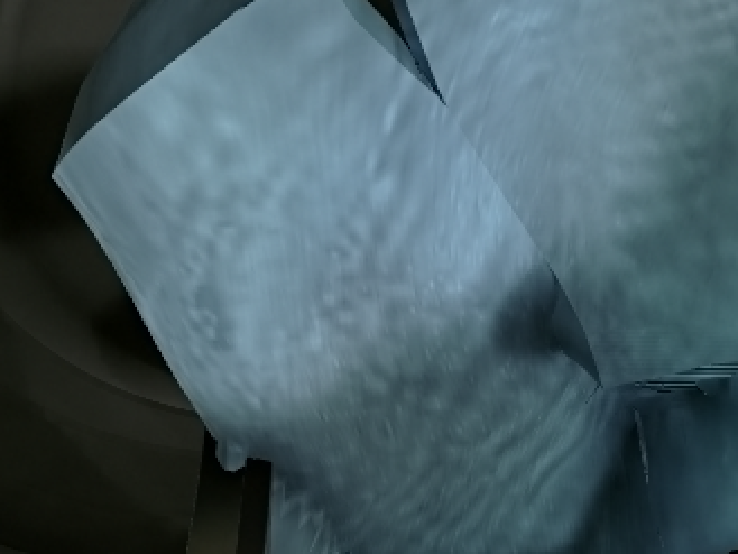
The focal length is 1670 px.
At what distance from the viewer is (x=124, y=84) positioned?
0.453 feet

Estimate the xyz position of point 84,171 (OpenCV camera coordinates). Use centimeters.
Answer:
(-2.4, -0.9, 14.2)

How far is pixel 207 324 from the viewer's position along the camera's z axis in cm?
14.9

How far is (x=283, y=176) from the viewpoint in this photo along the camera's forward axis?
13.9 centimetres

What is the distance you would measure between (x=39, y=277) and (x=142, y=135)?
22.0 cm

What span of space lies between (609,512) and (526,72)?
4.1 cm

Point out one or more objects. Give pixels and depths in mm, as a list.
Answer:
- blue towel [335,209]: 141 mm

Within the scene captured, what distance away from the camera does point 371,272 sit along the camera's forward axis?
0.471 feet

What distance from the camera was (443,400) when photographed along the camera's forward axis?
0.492 feet

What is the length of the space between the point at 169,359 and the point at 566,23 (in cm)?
4.8

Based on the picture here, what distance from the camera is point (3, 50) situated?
0.37 m

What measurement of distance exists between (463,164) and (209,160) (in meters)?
0.02

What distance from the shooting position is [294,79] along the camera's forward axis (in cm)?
13.5

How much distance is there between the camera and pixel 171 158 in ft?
0.46

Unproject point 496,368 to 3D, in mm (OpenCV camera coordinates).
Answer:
(11, 8, 148)
